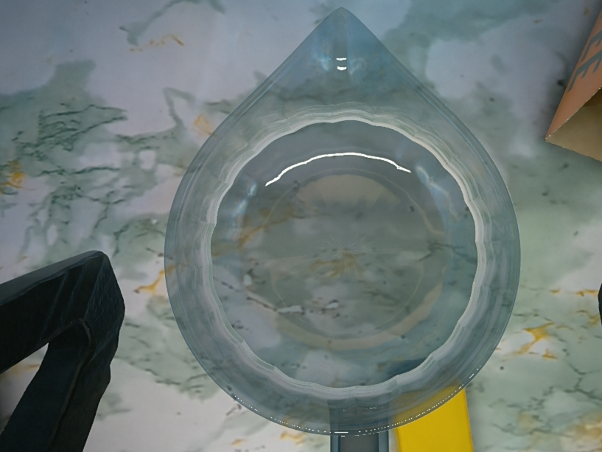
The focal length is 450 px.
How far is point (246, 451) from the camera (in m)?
0.19
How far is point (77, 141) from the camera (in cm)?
19.3
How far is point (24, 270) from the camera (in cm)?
19.2
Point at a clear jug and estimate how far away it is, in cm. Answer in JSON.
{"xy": [390, 203], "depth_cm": 18.9}
